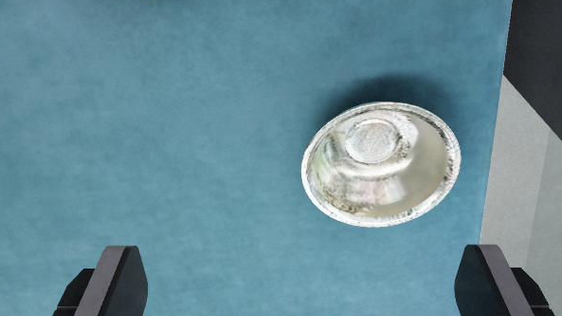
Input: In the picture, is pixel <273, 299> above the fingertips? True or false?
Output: False.
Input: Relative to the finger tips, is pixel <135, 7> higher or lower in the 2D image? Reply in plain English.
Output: Pixel <135, 7> is higher in the 2D image.
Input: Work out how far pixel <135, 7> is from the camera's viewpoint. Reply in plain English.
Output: I'd say 33.6 centimeters.
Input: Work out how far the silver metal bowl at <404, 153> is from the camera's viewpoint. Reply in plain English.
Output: I'd say 40.3 centimeters.
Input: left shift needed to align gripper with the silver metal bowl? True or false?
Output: false
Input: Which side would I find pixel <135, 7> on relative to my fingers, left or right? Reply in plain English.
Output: Left, as far as I can tell.
